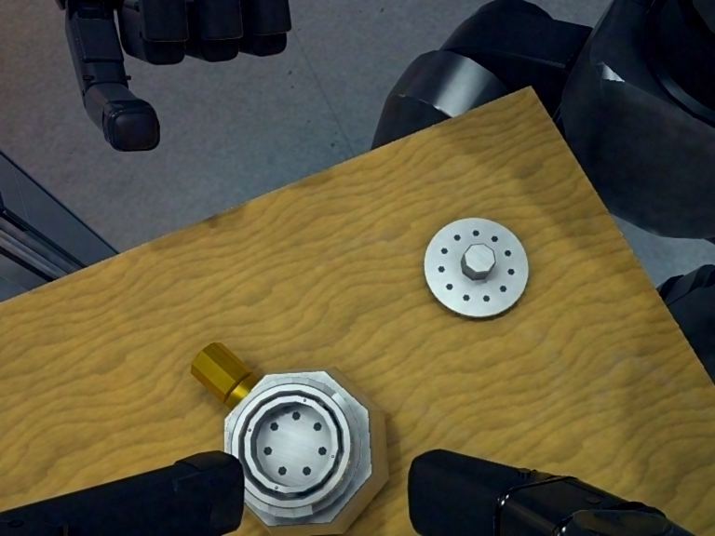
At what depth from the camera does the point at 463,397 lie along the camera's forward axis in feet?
0.804

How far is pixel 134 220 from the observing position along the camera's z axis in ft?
3.701

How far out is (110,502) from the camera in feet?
0.384

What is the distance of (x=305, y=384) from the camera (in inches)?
7.83

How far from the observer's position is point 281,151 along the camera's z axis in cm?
116.0

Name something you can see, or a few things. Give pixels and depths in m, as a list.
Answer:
- valve (216, 368): 0.221 m

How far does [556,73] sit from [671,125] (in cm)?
7.8

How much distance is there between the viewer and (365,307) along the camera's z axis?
257mm

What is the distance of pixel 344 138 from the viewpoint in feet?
3.819

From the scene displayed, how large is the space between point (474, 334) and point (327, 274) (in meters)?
0.064

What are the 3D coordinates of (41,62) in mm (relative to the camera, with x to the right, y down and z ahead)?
(-613, -398, 1236)

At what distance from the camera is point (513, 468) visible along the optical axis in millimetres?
130

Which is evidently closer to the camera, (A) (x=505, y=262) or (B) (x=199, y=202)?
(A) (x=505, y=262)

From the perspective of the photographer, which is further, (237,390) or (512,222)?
(512,222)

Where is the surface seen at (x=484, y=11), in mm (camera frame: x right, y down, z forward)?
(81, -163, 404)

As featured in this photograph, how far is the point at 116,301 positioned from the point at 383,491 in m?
0.131

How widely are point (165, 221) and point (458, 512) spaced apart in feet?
3.511

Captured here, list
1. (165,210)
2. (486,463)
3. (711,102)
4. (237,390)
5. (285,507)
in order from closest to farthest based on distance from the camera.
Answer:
(486,463) → (285,507) → (237,390) → (711,102) → (165,210)
